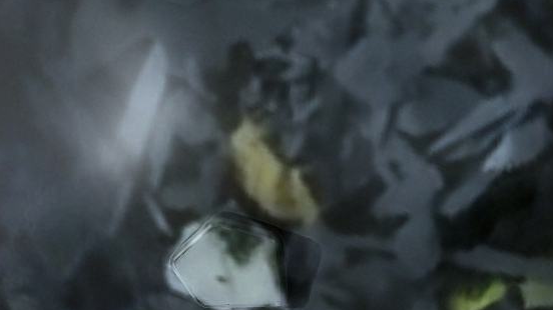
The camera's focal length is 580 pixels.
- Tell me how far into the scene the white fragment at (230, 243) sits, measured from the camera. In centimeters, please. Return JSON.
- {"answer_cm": 9.9}
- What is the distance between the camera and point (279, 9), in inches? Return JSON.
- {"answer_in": 4.1}
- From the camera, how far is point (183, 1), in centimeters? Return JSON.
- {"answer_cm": 10.9}
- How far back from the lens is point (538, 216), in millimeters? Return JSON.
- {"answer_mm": 95}
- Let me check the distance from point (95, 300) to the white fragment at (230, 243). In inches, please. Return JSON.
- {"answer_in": 1.2}
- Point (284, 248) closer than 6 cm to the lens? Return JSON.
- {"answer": false}
